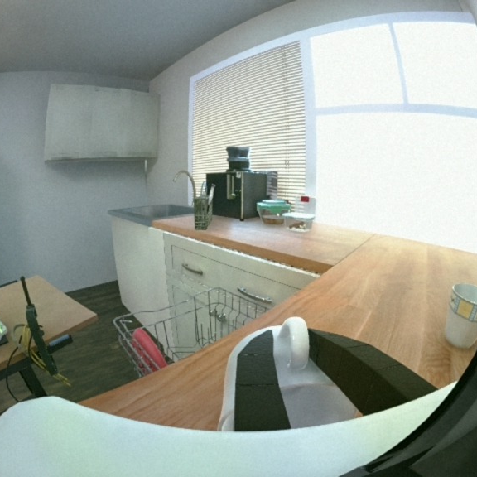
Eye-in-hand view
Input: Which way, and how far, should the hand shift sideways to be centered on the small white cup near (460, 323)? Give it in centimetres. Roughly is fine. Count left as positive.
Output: -28
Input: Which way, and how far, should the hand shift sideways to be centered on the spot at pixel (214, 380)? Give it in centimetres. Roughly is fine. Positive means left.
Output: +6
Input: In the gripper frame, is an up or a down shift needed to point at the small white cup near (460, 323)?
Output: down
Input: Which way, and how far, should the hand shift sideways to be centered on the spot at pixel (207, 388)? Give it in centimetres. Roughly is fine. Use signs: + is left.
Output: +6
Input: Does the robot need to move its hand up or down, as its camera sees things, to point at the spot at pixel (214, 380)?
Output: down
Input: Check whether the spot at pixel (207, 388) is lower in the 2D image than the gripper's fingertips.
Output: yes
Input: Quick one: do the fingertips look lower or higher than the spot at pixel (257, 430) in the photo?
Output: higher
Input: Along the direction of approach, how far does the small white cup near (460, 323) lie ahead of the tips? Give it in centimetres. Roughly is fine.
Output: 6
